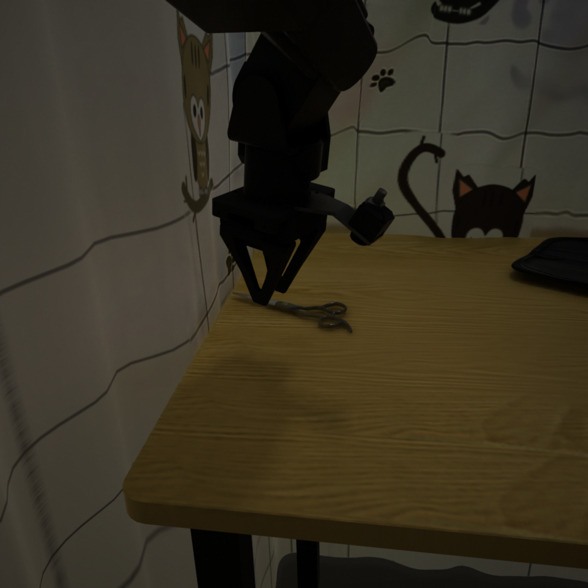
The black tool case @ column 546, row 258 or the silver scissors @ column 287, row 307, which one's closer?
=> The silver scissors.
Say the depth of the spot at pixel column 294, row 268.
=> Around 0.550 meters.
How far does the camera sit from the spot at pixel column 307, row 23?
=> Around 0.303 meters.
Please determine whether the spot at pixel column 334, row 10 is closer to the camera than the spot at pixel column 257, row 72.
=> Yes.
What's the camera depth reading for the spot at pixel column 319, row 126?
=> Around 0.498 meters.
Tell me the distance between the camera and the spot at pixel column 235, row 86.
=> Around 0.460 meters.
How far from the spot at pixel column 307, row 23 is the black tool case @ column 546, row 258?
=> Around 0.625 meters.
